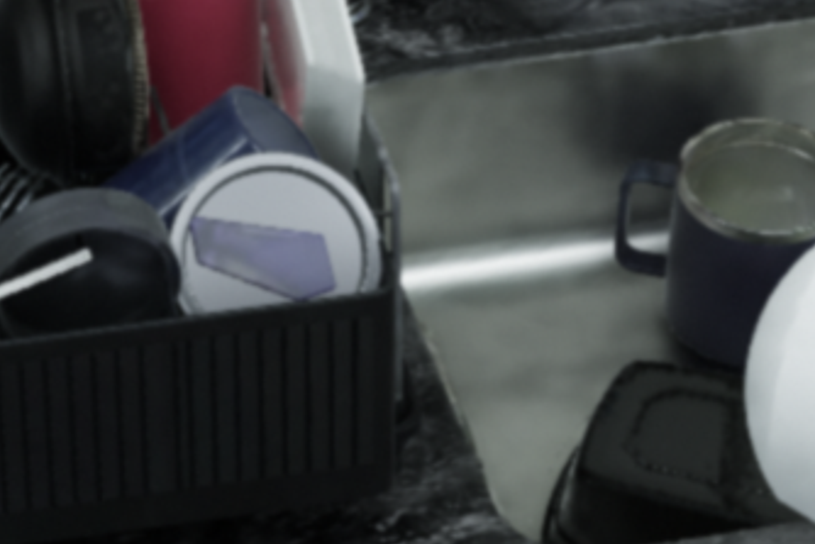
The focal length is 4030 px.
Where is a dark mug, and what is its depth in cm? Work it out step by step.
Pixel: (723, 274)
Edge pixels: (663, 297), (789, 122)
Size in pixels = √((789 - 663)² + (297 - 122)²) = 216 px
True size ≈ 11.4 cm
Depth = focal length × true size / size in pixels = 4030 × 11.4 / 216 = 212.7 cm
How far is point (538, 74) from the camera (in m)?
2.123
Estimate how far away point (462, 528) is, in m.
1.781
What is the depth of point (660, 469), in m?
1.956
